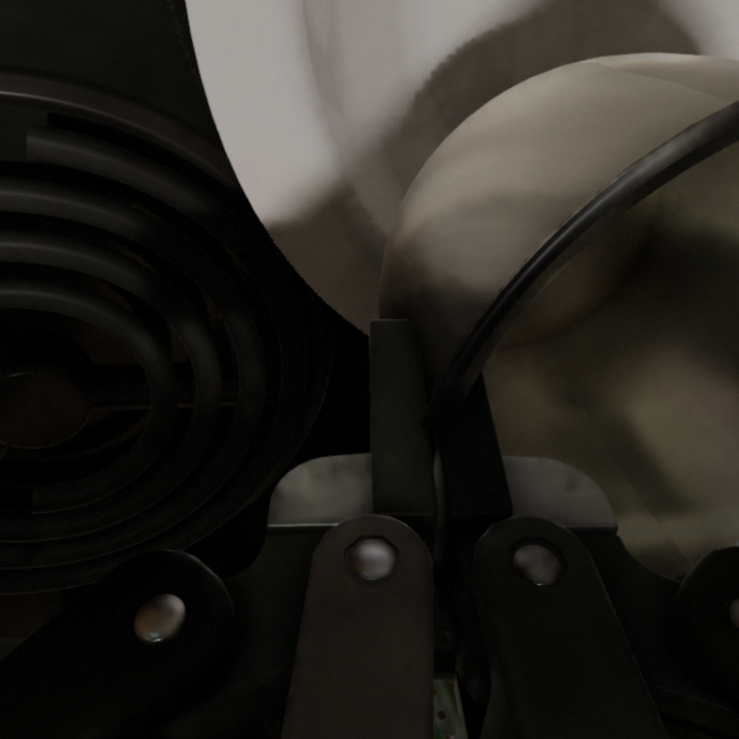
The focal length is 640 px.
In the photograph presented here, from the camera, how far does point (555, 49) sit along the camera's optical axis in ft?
0.56

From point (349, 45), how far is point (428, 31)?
28 millimetres

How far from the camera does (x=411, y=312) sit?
0.10 metres

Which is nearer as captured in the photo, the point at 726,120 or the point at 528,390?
the point at 726,120

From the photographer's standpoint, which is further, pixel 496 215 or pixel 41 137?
pixel 41 137

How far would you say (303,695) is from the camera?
5.4 cm

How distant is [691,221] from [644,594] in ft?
0.35

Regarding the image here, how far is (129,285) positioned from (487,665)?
13.0 centimetres

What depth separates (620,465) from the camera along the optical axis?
0.482 feet

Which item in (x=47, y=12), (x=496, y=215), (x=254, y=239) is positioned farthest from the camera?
(x=254, y=239)

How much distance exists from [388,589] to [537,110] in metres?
0.07

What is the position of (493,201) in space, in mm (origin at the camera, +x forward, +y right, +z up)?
(85, 17, 23)

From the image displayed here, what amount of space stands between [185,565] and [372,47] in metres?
0.13

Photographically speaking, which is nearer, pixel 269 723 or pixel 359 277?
pixel 269 723

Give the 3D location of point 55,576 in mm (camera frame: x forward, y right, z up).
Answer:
(220, -105, -68)

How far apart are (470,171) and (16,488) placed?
18.6 cm

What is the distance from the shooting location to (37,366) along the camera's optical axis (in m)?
0.17

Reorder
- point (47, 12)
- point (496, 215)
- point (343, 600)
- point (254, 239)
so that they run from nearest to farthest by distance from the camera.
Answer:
point (343, 600), point (496, 215), point (47, 12), point (254, 239)

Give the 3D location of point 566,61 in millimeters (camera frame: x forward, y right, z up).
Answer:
(173, 55, 86)

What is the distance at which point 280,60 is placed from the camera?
0.12 m

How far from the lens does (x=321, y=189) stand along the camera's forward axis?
0.462ft

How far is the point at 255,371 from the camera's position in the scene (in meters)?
0.19

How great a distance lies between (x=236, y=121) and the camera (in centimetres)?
12.5
